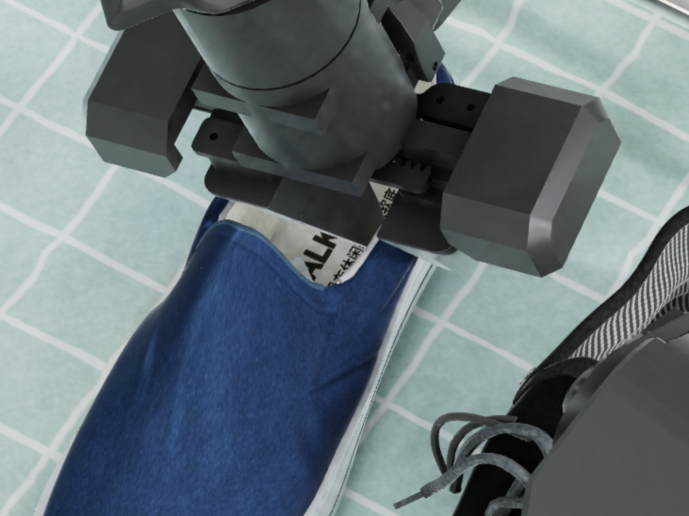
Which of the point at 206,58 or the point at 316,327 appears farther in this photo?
the point at 316,327

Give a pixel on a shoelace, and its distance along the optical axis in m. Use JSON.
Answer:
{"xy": [505, 464], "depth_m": 1.540}

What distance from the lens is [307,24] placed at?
58.50 inches

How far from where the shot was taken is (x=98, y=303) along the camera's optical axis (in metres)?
1.698

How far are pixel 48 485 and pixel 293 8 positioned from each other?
9.26 inches

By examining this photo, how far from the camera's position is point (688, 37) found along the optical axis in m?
1.749

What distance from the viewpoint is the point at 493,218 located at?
152.7 cm

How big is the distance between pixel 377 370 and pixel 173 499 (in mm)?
102

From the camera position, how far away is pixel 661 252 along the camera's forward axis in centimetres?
159.6

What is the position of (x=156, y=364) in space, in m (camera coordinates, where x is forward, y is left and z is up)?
(1.602, 0.065, -0.037)

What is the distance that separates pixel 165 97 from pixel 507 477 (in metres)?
0.178

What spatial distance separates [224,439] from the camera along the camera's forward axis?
1.596 m

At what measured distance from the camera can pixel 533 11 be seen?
1.759 metres

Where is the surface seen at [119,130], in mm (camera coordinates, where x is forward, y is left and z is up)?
(1596, 78, 44)

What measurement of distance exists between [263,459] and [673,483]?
0.507m

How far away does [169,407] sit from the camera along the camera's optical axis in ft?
5.233
